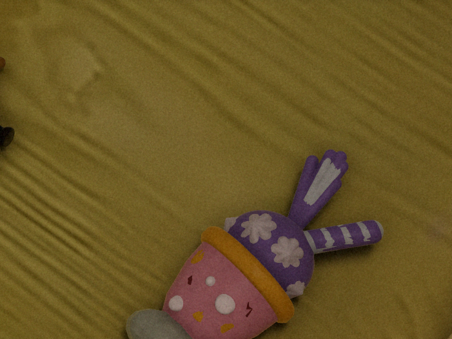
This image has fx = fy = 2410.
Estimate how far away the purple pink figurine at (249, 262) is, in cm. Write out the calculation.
Physical size ≈ 4.3 cm
Edges: (223, 227), (290, 319)
Apparent size = √((290 - 223)² + (319 - 227)²) = 114 px
Depth = focal length × physical size / apparent size = 2410 × 4.3 / 114 = 90.9 cm
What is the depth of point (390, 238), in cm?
93.5
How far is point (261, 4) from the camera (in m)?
0.973
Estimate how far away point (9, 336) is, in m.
0.923
